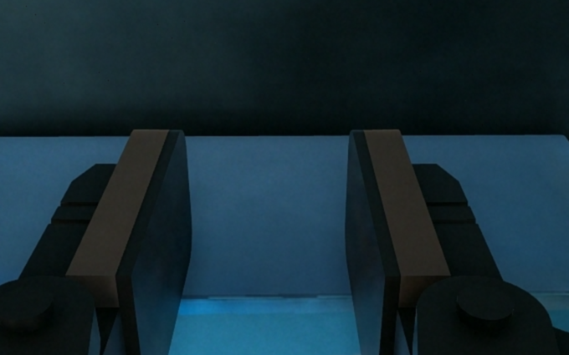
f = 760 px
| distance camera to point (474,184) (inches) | 5.4 |
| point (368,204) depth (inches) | 3.5 |
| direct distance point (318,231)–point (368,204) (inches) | 1.4 |
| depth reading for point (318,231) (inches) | 4.8 |
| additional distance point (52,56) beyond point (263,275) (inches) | 1.4 |
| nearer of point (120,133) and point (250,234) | point (250,234) |
